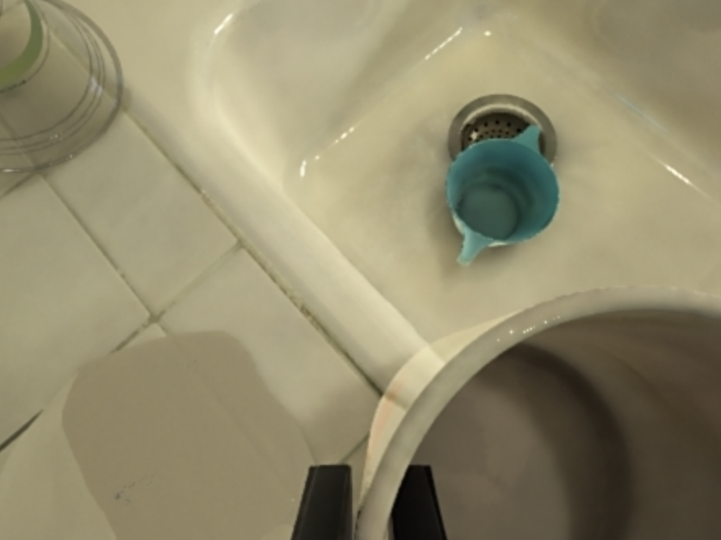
The sideways and vertical offset from the gripper's axis to the blue cup at (483, 196) is 107 mm to the right and 75 mm up.
The plastic bag at (206, 454) lies roughly 153 mm from the fingertips.
Ignoring sideways offset, the blue cup at (483, 196) is ahead of the fingertips along the tool axis by 380 mm.
